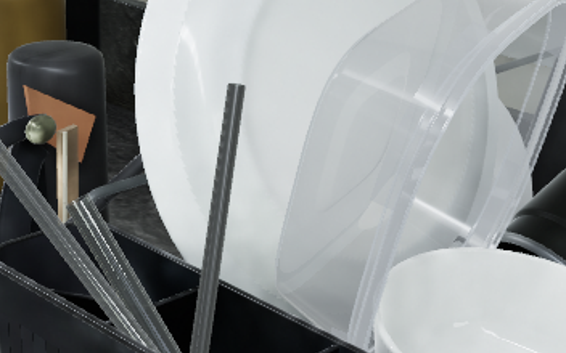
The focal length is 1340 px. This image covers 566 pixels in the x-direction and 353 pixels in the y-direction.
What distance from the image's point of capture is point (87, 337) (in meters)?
0.523

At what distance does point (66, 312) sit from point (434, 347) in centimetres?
15.6

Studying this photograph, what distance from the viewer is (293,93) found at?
1.984 ft

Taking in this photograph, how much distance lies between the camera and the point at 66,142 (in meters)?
0.683

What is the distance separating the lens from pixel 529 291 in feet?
1.892

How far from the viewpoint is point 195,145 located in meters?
0.578

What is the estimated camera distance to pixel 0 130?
69.6 cm

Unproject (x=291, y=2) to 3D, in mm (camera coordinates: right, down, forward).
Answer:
(4, -79, 605)

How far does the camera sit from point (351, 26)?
0.629 metres

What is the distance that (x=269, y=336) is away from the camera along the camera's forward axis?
20.96 inches

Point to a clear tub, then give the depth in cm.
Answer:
[430, 79], 47.1 cm

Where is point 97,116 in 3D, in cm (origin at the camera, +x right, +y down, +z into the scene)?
(-10.9, -3.5, 78.4)
